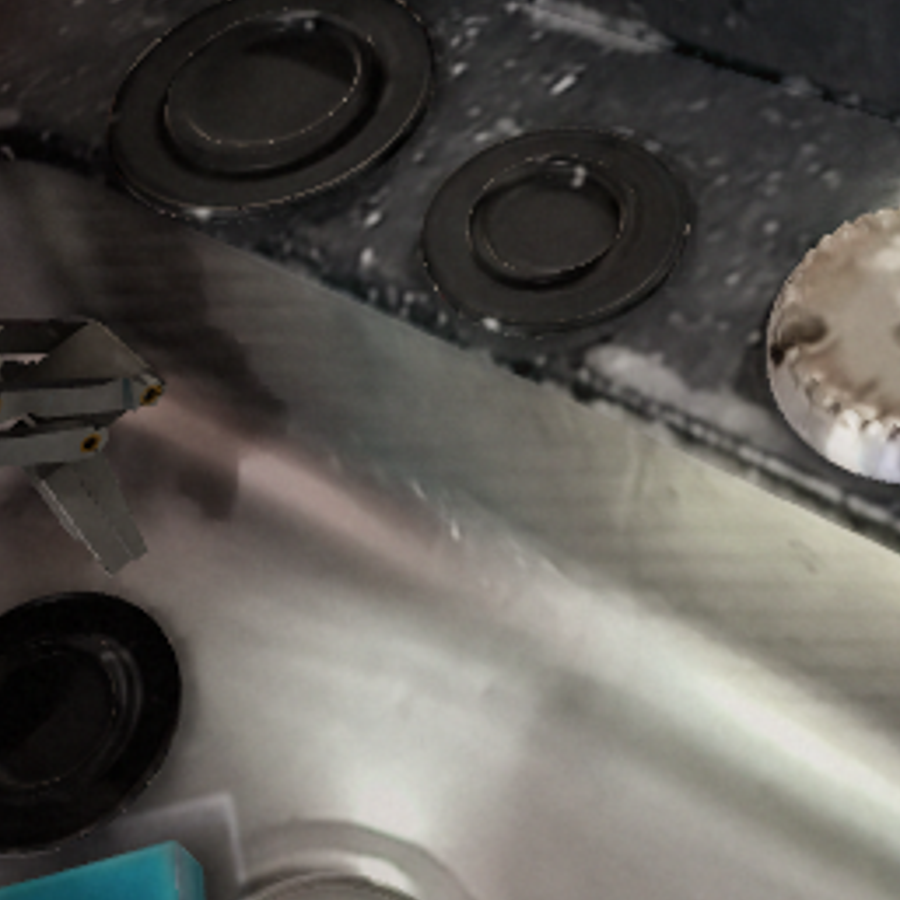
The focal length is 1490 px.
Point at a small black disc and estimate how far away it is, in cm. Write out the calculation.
Pixel: (523, 267)
Opposite edges: (420, 232), (685, 232)
Size in pixels = 685 − 420 = 265 px
True size ≈ 6.7 cm
Distance = focal length × true size / size in pixels = 1490 × 6.7 / 265 = 37.7 cm
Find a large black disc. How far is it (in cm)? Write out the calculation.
Pixel: (204, 145)
Opposite edges: (112, 164), (429, 37)
Size in pixels = √((429 − 112)² + (164 − 37)²) = 341 px
True size ≈ 9.5 cm
Distance = focal length × true size / size in pixels = 1490 × 9.5 / 341 = 41.5 cm
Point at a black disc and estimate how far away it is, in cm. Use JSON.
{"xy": [85, 712], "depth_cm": 45.0}
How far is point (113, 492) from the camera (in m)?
0.41
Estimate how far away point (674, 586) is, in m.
0.38
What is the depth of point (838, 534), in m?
0.32
